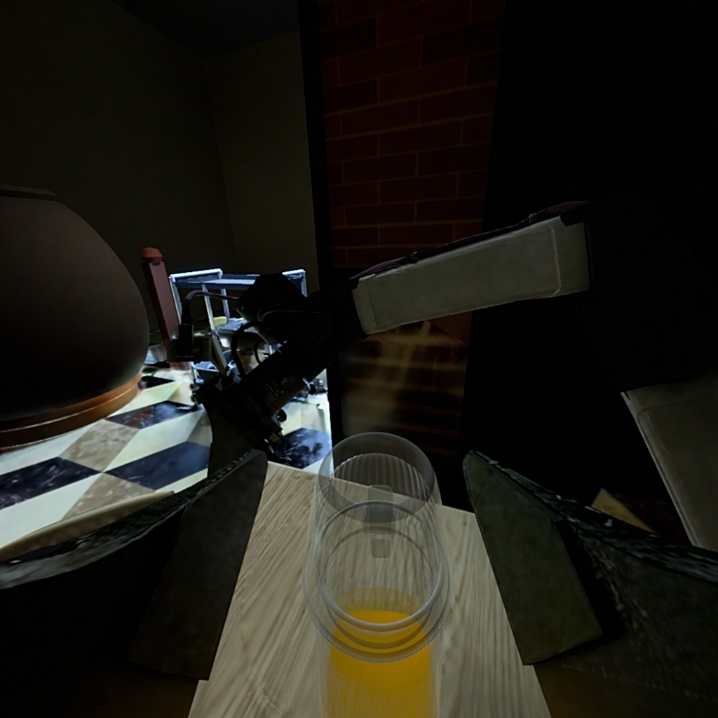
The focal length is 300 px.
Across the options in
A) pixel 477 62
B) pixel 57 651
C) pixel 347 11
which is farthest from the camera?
pixel 347 11

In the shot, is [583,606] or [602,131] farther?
[602,131]

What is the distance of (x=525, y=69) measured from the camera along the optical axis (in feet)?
3.44

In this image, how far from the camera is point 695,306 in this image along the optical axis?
0.17 metres

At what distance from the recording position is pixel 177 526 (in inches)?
2.88

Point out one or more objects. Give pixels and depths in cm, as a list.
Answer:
- clear glass (372, 533): 12.4 cm

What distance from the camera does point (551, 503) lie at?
7.7 cm

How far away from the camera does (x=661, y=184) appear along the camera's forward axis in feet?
3.38

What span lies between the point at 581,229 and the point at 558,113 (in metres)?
1.29

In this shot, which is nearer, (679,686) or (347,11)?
(679,686)

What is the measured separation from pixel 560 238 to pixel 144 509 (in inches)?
10.11

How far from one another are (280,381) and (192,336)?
99 millimetres

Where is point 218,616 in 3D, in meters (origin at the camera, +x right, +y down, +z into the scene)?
(-0.042, 0.077, 0.090)

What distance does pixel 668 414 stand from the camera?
0.685 feet

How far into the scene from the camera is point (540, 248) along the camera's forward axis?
21.1 cm

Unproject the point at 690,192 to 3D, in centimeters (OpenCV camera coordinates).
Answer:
(111.9, -56.3, 101.4)

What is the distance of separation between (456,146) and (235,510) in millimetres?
1039

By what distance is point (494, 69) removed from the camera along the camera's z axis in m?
0.76
